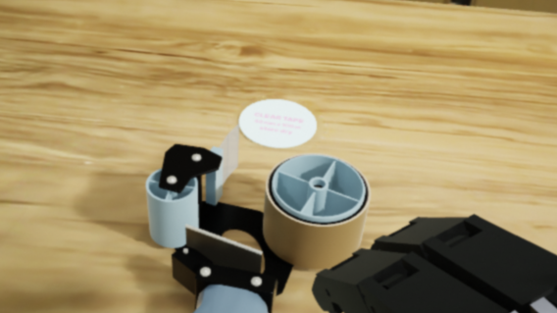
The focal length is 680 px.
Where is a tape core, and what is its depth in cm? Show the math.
Location: (294, 249)
Edges: (263, 207), (366, 214)
Apparent size = √((366 - 263)² + (214 - 207)²) = 103 px
True size ≈ 7.7 cm
Depth = focal length · true size / apparent size = 680 · 7.7 / 103 = 50.8 cm
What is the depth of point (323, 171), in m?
0.548
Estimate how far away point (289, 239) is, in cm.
50.5
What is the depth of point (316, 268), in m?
0.518
